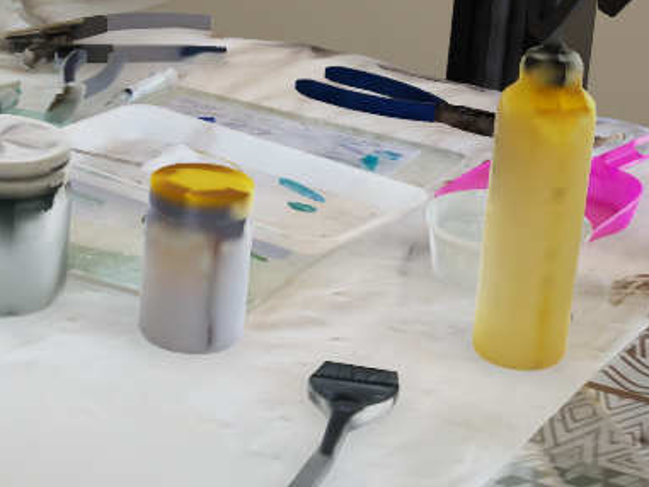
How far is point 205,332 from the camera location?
1876 mm

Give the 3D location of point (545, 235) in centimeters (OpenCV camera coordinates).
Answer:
(14.0, -0.5, 186.8)

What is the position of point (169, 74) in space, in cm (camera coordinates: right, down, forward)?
(-12.5, -13.7, 237.9)

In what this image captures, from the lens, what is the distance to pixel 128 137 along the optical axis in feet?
7.334

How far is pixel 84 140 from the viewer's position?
2.204m

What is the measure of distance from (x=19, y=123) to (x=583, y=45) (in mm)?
832

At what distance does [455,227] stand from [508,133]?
0.717 feet

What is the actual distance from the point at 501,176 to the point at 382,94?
0.549 metres

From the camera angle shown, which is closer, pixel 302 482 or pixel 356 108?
pixel 302 482

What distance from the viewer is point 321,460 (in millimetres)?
1730

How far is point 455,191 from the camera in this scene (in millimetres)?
2196

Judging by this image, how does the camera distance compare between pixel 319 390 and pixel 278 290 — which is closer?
pixel 319 390

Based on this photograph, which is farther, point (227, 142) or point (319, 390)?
point (227, 142)

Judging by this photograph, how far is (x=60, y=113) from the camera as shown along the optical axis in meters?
2.252

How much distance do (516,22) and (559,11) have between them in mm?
528

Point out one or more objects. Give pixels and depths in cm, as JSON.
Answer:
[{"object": "jar", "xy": [0, 229], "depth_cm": 188.3}, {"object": "yellow bottle", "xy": [522, 176], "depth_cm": 185.6}, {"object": "blue handled nippers", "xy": [399, 99], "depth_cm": 235.4}]

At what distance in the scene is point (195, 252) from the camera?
73.00 inches

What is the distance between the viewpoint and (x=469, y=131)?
233.7cm
